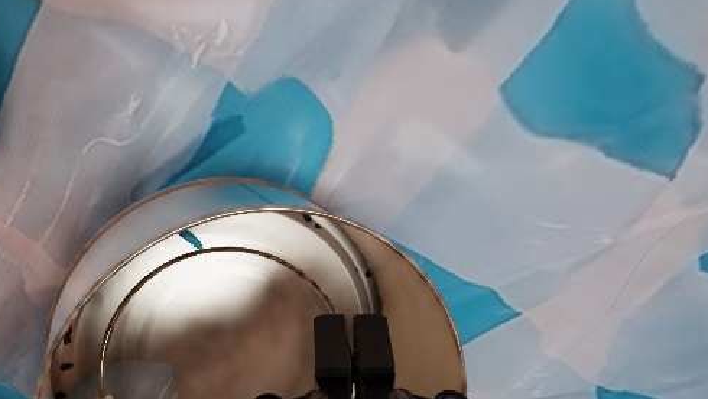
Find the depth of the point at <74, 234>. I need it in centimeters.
Approximately 18.7 cm.

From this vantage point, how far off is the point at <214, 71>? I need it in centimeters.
Depth: 20.5 cm.

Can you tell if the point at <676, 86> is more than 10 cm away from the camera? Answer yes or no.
yes

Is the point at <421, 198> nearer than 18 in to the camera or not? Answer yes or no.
yes

